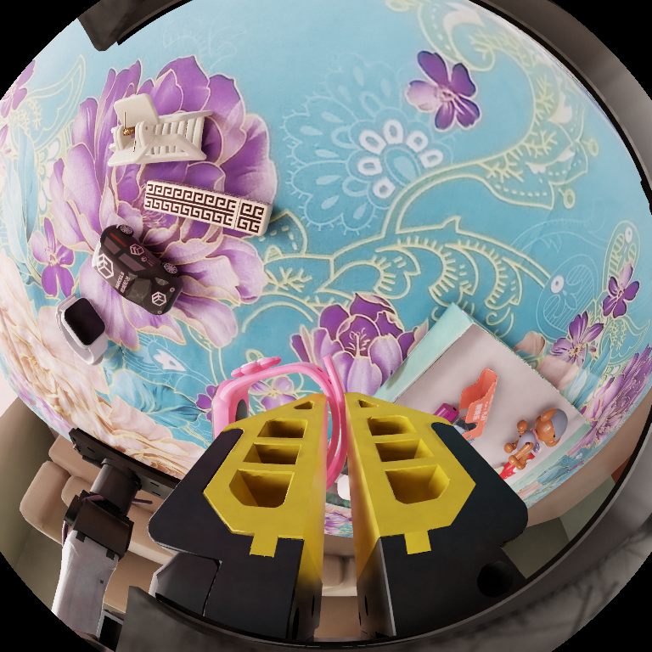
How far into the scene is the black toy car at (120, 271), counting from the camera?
13.1 centimetres.

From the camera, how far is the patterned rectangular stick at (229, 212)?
13.4 centimetres.

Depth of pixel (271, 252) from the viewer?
15.8 centimetres.

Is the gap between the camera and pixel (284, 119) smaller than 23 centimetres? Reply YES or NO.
YES.

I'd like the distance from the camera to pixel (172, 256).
16.1 centimetres.

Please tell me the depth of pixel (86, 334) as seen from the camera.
15.9 centimetres.

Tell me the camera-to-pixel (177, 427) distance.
24.5 centimetres.

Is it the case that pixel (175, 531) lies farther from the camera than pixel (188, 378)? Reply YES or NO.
NO.

